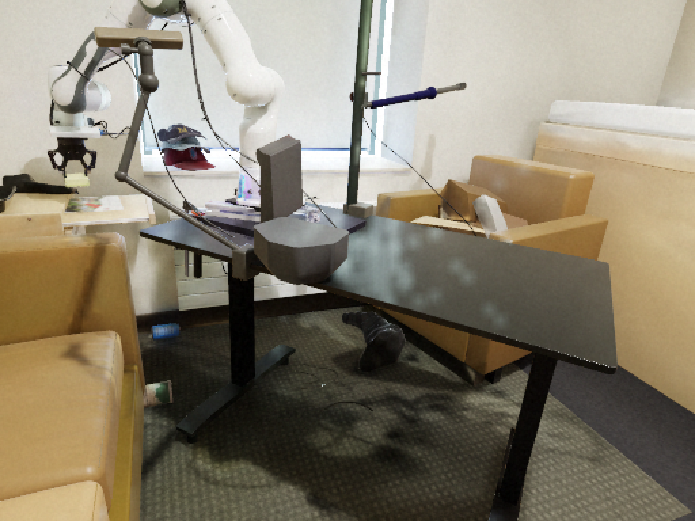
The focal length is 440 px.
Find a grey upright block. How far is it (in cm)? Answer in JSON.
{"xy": [288, 190], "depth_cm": 115.9}
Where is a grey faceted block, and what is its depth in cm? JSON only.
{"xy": [287, 250], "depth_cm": 93.0}
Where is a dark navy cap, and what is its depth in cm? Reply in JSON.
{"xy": [168, 133], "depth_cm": 194.5}
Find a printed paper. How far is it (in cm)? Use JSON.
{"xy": [98, 204], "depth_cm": 162.4}
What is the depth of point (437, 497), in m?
1.361
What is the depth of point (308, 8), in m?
2.224
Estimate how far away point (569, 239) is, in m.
1.815
